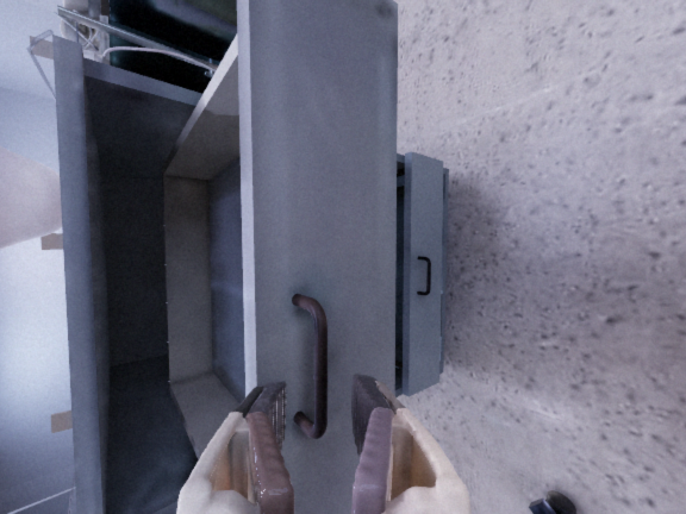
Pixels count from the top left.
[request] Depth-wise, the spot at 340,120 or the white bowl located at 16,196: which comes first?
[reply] The spot at 340,120
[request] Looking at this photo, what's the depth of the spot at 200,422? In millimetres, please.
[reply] 463 millimeters
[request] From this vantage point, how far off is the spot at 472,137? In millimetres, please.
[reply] 815 millimeters
